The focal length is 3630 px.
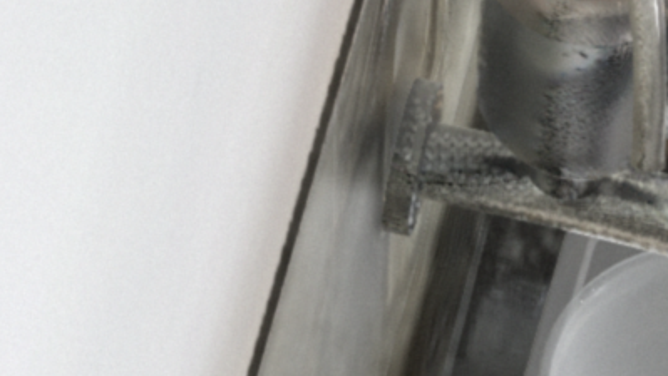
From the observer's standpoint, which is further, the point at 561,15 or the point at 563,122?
the point at 563,122

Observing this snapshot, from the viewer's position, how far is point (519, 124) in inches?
40.62

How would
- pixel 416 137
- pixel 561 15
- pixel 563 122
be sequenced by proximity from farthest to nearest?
pixel 416 137 > pixel 563 122 > pixel 561 15

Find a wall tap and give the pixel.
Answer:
[616,20]

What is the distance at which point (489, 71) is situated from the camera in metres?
1.03

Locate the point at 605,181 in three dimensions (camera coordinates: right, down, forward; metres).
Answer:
(0.082, -0.002, 1.096)

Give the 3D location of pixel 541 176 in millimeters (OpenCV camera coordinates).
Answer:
(62, -4, 1088)

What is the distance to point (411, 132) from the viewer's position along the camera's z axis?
1090 mm

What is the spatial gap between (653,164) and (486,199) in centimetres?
18.5

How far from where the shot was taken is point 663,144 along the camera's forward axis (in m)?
0.92

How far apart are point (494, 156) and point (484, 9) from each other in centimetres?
10.1

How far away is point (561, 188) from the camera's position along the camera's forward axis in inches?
42.84

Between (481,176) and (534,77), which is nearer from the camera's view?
(534,77)

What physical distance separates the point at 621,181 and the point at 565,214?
0.02 m

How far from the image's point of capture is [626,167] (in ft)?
3.43

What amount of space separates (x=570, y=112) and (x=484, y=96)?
40 mm

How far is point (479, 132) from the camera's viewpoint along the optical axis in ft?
3.63

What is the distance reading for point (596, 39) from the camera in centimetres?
95.9
